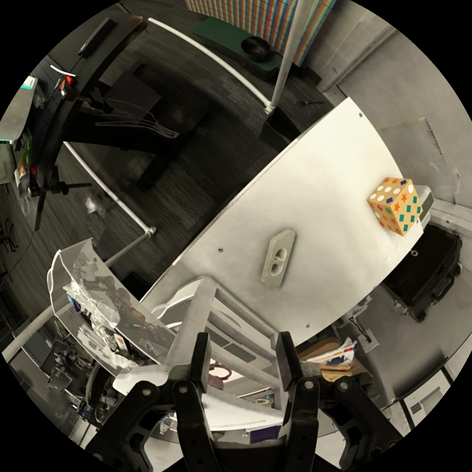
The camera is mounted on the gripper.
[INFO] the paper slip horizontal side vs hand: left
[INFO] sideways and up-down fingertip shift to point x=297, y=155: 75 mm to the right, 137 mm up
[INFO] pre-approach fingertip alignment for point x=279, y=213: 54 mm to the right, 57 mm up
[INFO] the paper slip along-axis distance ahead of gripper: 26 mm
